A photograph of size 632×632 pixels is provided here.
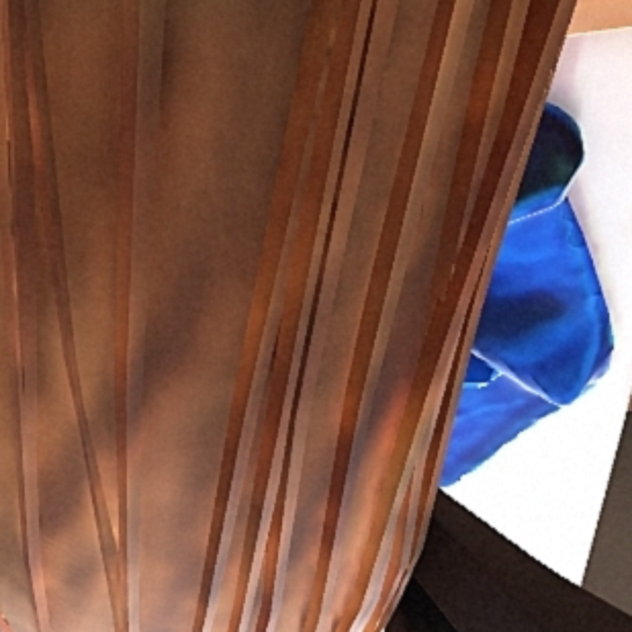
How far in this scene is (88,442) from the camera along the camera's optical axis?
6.4 centimetres

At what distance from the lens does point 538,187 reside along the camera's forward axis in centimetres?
25.2

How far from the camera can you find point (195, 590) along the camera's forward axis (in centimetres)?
8.6

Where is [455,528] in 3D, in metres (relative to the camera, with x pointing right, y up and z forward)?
(0.014, -0.023, 0.096)

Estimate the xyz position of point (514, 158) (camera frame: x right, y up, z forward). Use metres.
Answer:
(0.010, 0.009, 0.046)

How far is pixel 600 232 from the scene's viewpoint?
0.969 feet

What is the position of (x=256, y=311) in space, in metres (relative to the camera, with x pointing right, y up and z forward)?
(-0.004, 0.000, 0.049)

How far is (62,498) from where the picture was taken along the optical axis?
0.074 meters

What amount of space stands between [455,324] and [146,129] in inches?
1.07

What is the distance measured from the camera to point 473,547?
91 millimetres

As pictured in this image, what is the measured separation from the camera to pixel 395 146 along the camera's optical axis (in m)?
0.043

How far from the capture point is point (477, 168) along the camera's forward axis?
0.151 ft

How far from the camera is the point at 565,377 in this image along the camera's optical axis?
0.319 meters
